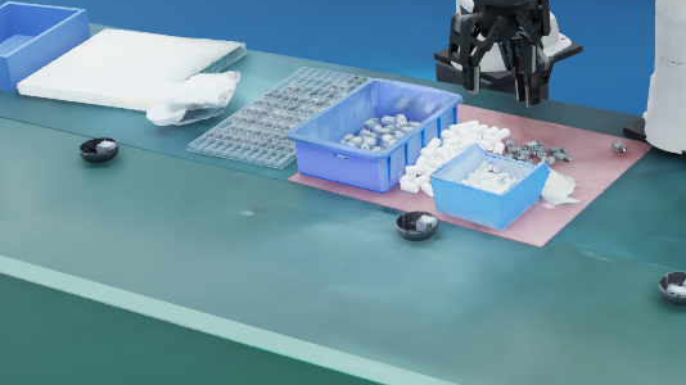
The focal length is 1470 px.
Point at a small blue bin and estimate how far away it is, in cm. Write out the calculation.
Position in the image: (529, 189)
Endpoints: (432, 172), (538, 199)
Size in pixels = √((538 − 432)² + (199 − 172)²) = 109 px
Physical size ≈ 15.7 cm
Distance = focal length × physical size / size in pixels = 1470 × 15.7 / 109 = 211.7 cm
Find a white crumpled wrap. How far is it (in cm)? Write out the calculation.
Position in the image: (183, 99)
Endpoints: (150, 108), (237, 88)
Size in pixels = √((237 − 150)² + (108 − 88)²) = 89 px
Physical size ≈ 14.6 cm
Distance = focal length × physical size / size in pixels = 1470 × 14.6 / 89 = 241.1 cm
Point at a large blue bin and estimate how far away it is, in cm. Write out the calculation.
Position in the image: (364, 104)
Endpoints: (313, 176), (447, 91)
Size in pixels = √((447 − 313)² + (176 − 91)²) = 159 px
Physical size ≈ 25.6 cm
Distance = focal length × physical size / size in pixels = 1470 × 25.6 / 159 = 236.7 cm
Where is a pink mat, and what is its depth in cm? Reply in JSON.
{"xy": [589, 167], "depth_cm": 219.2}
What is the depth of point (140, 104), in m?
2.439
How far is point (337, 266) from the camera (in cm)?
196.5
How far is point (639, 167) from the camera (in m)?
2.190
